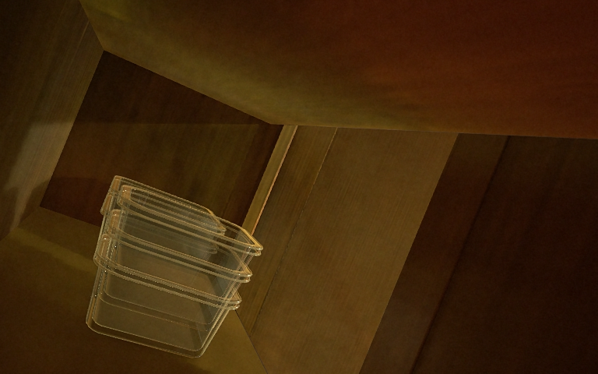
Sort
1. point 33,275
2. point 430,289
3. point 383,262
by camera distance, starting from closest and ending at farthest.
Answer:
point 430,289 < point 33,275 < point 383,262

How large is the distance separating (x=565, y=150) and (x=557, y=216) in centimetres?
4.2

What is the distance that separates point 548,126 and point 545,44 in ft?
0.30

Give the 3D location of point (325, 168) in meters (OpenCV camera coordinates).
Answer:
(0.040, -0.028, 0.793)

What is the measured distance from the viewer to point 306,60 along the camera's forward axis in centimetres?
31.1

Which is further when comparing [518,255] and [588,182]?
[518,255]

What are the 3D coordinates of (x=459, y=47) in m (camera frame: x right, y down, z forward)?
(0.060, -0.052, 0.194)

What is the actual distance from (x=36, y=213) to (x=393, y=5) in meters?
0.64

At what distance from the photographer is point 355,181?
785 mm

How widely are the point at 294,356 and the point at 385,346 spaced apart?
0.42 metres

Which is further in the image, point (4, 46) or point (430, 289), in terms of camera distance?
point (430, 289)

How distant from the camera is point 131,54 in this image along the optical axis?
65.3cm

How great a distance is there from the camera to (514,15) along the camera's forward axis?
153 millimetres

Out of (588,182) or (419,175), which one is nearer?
(588,182)

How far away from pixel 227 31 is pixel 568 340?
0.838 feet

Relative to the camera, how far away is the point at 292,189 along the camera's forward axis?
79.7 centimetres

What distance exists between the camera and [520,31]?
6.36 inches

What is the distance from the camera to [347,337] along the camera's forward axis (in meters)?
0.77

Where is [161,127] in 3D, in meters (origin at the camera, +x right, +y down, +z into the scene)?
(-0.203, -0.088, 0.764)

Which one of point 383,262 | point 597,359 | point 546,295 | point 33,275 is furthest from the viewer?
point 383,262

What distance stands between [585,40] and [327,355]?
0.69 meters

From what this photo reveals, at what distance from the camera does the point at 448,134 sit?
768 millimetres

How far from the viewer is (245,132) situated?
0.80m
